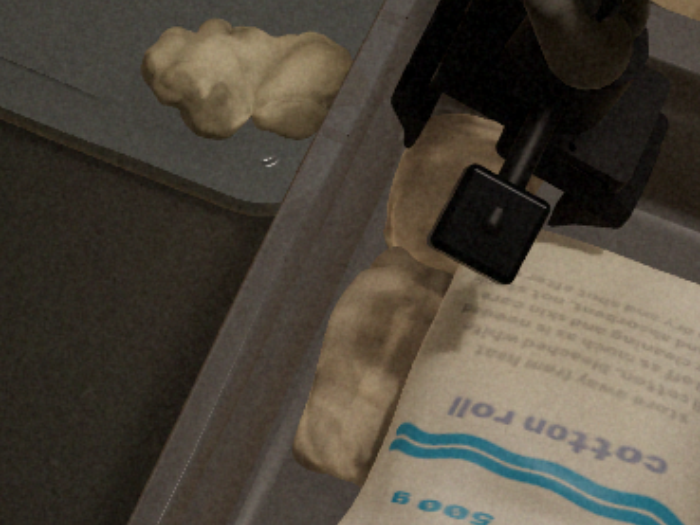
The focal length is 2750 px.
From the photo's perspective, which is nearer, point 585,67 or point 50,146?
point 585,67

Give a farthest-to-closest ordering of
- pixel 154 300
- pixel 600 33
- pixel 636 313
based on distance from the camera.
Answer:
1. pixel 154 300
2. pixel 636 313
3. pixel 600 33

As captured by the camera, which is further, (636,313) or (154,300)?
(154,300)

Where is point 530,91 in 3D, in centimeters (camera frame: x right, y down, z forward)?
(8.2, -7.7, 124.3)

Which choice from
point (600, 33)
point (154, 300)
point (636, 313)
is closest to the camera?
point (600, 33)

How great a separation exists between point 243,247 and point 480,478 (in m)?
0.217

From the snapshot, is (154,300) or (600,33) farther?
(154,300)

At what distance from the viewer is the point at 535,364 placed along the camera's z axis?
126.8 cm

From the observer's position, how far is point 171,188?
140.6 centimetres

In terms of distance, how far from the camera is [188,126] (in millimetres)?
1401

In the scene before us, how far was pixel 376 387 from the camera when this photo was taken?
51.35 inches

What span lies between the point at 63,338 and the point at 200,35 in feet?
0.604

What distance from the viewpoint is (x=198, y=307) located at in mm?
1373

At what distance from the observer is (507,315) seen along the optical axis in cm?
128.5

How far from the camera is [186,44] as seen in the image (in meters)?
1.410

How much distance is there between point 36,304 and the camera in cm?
136.8

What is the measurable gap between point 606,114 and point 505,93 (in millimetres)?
48

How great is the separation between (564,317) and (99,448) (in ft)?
0.772

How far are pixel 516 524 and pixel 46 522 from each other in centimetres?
23.2

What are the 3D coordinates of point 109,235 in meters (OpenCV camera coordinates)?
(-0.122, -0.013, 1.390)

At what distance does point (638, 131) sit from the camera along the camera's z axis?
4.183 ft

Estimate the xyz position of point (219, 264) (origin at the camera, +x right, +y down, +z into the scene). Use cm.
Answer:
(-6.6, 0.1, 138.6)
